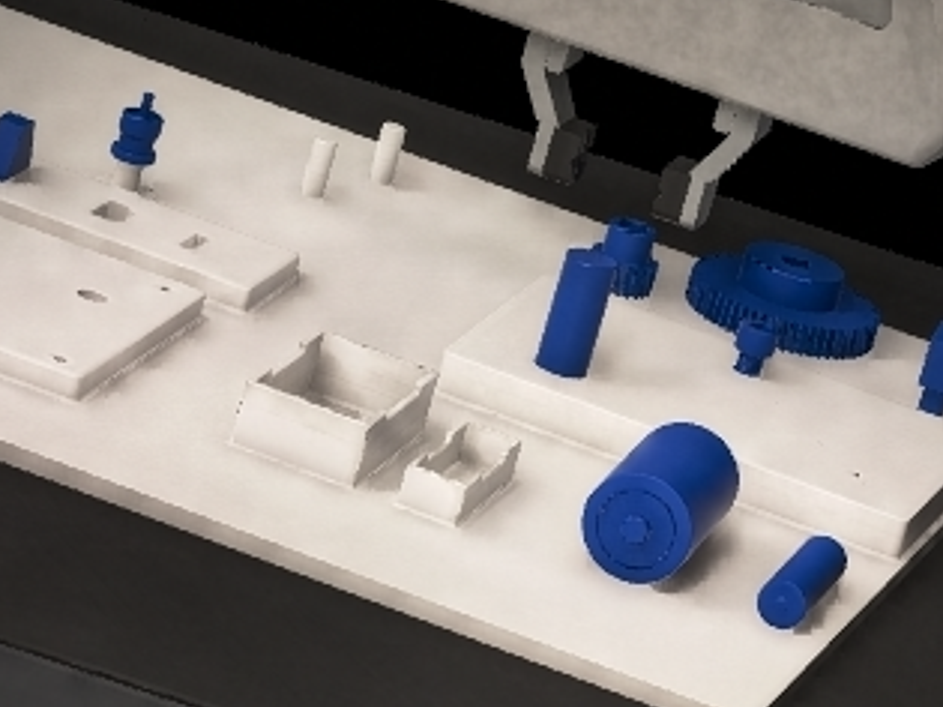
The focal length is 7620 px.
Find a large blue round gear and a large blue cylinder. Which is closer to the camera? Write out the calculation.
Large blue round gear: pixel (845, 325), depth: about 242.2 cm
Large blue cylinder: pixel (657, 531), depth: about 216.9 cm
Compare the depths: 216.9 < 242.2
Closer to the camera: large blue cylinder
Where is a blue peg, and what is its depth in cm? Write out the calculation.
Location: (567, 340)
Edge pixels: (559, 373), (594, 252)
Size in pixels = sqrt((594 - 559)^2 + (373 - 252)^2) = 126 px
Actual size: about 3.8 cm
Depth = focal length * actual size / size in pixels = 7620 * 3.8 / 126 = 229.8 cm
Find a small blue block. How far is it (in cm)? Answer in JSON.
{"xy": [1, 160], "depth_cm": 233.0}
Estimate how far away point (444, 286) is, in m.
2.38
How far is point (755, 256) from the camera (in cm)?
242.8
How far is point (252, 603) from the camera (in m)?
2.10
